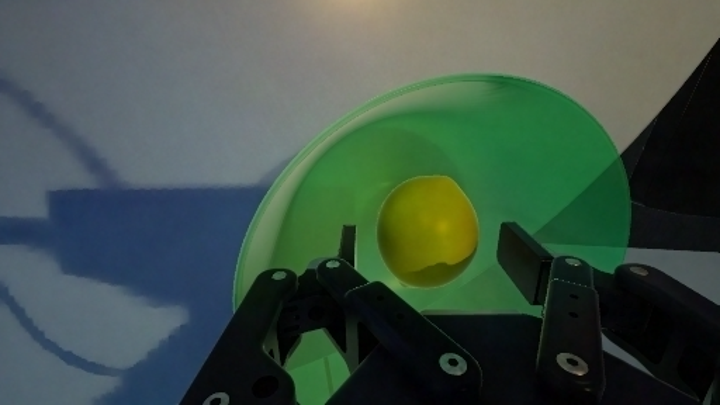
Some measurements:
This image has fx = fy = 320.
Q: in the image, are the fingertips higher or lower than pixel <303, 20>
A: In the image, the fingertips appear lower than pixel <303, 20>.
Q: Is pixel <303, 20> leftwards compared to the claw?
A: yes
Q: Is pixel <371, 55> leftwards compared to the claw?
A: yes
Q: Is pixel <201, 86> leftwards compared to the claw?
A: yes
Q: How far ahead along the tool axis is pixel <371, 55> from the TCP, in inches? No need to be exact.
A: About 1 inch, forward only.
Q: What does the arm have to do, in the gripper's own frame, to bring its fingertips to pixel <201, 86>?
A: Move the gripper 0.108 meters left, 0.073 meters up and 0.005 meters forward.
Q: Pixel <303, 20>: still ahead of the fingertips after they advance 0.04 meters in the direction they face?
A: no
